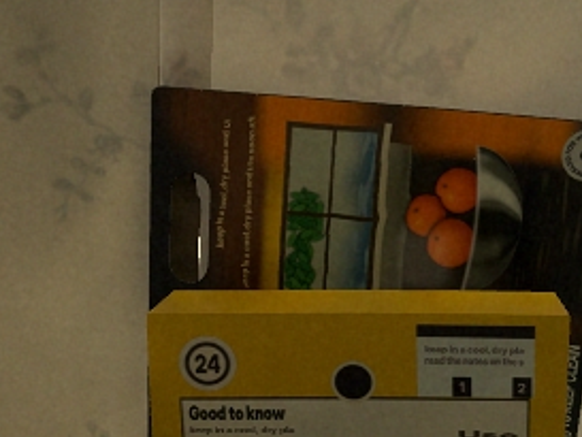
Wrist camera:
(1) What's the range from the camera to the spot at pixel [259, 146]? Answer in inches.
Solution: Somewhere near 9.1 inches.
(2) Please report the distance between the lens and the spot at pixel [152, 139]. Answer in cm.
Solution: The depth is 23.6 centimetres.
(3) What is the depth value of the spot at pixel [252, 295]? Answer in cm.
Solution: The depth is 16.4 centimetres.
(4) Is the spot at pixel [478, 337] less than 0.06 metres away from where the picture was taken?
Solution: Nope
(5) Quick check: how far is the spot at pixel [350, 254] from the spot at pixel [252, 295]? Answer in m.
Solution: It's about 0.074 metres.
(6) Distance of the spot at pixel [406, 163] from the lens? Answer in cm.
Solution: Around 22.7 centimetres.
